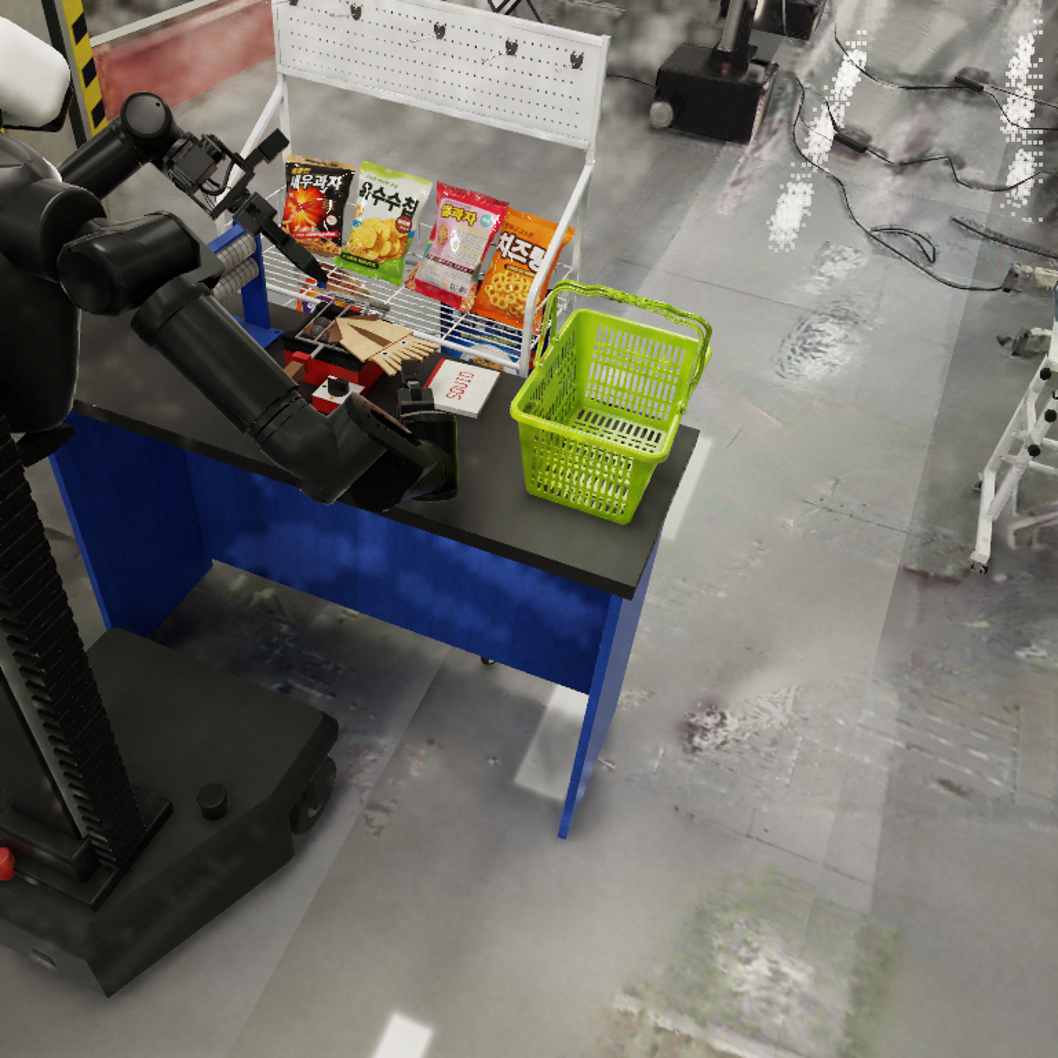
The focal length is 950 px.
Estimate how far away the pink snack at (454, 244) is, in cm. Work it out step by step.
Real size ≈ 22.9 cm
Edges: (435, 298), (473, 191)
Size in the image = √((473 - 435)² + (298 - 191)²) = 114 px
Distance = focal length · real size / size in the image = 950 · 22.9 / 114 = 190.8 cm
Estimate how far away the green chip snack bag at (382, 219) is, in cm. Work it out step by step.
Real size ≈ 22.6 cm
Edges: (365, 275), (397, 171)
Size in the image = √((397 - 365)² + (275 - 171)²) = 109 px
Distance = focal length · real size / size in the image = 950 · 22.6 / 109 = 197.0 cm
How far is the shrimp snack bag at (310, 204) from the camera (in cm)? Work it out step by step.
Real size ≈ 13.0 cm
Edges: (285, 200), (344, 211)
Size in the image = √((344 - 285)² + (211 - 200)²) = 60 px
Distance = focal length · real size / size in the image = 950 · 13.0 / 60 = 205.8 cm
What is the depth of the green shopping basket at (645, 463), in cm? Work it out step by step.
Real size ≈ 35.0 cm
Edges: (567, 505), (640, 297)
Size in the image = √((640 - 567)² + (505 - 297)²) = 220 px
Distance = focal length · real size / size in the image = 950 · 35.0 / 220 = 151.1 cm
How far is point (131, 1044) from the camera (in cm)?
175.7
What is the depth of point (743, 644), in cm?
258.6
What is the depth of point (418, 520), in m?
1.544
